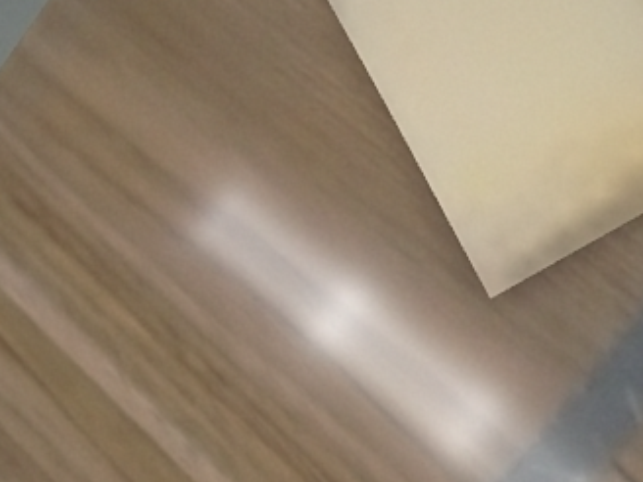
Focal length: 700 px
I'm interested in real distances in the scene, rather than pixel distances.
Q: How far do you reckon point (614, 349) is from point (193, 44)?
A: approx 0.155 m
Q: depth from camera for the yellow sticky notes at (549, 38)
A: Approximately 0.187 m.
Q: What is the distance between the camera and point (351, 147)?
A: Its depth is about 0.208 m.
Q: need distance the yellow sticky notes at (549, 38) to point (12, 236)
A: Around 0.183 m, point to point.
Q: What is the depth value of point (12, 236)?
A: 0.237 m.
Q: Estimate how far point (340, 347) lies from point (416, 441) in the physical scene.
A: About 0.034 m.
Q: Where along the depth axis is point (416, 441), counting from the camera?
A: It's 0.202 m away.
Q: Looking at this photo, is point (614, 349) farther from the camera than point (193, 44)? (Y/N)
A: N
